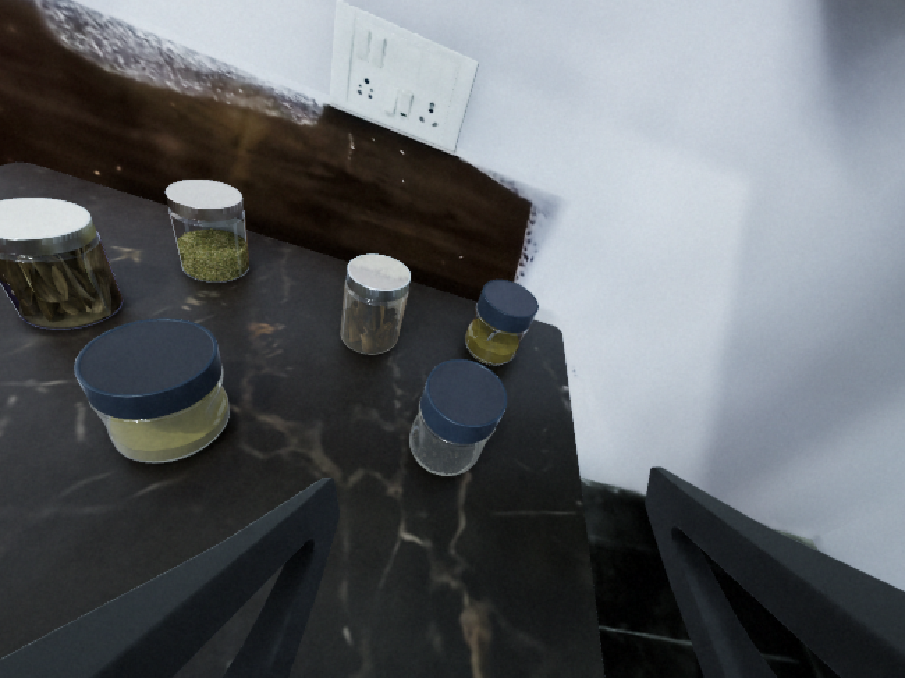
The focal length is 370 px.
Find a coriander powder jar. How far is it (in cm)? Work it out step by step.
Pixel: (493, 348)
Opposite edges: (468, 328), (517, 350)
Apparent size = √((517 - 468)² + (350 - 328)²) = 54 px
True size ≈ 8.3 cm
Depth = focal length × true size / apparent size = 370 × 8.3 / 54 = 56.9 cm
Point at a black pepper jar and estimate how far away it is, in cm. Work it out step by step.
Pixel: (447, 461)
Opposite edges: (411, 430), (477, 458)
Apparent size = √((477 - 411)² + (458 - 430)²) = 72 px
True size ≈ 7.9 cm
Depth = focal length × true size / apparent size = 370 × 7.9 / 72 = 40.6 cm
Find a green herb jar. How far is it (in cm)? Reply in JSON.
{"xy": [206, 242], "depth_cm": 47.3}
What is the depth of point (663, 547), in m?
0.10
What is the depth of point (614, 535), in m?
1.17
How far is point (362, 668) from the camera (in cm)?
28.1
